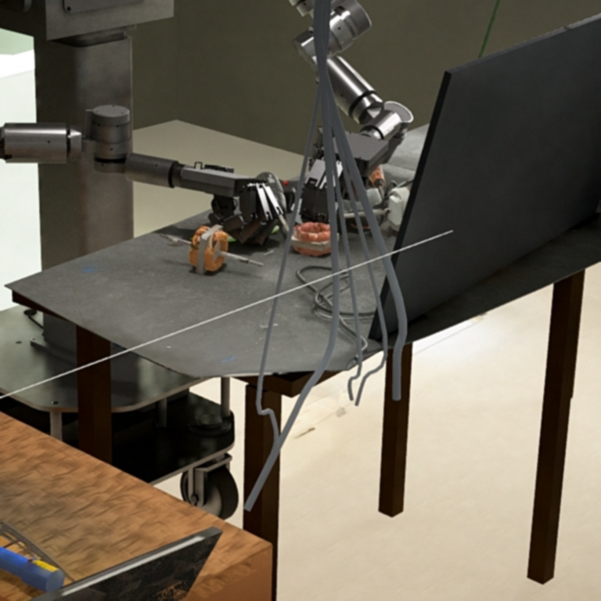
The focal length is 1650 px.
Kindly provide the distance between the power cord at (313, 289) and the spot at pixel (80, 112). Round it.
~0.7 m
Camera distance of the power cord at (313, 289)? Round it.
~2.7 m
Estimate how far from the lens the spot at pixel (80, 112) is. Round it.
~3.1 m
